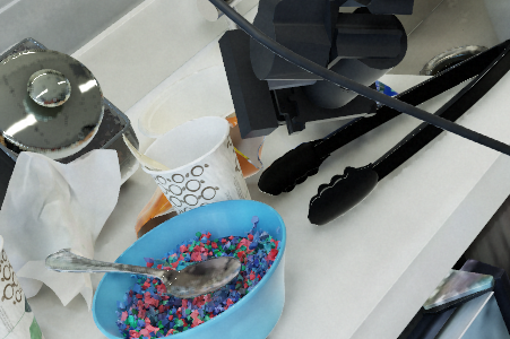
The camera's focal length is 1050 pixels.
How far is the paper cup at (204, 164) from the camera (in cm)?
95.2
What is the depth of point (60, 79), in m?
1.08
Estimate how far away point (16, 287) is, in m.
0.94
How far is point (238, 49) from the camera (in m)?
0.89
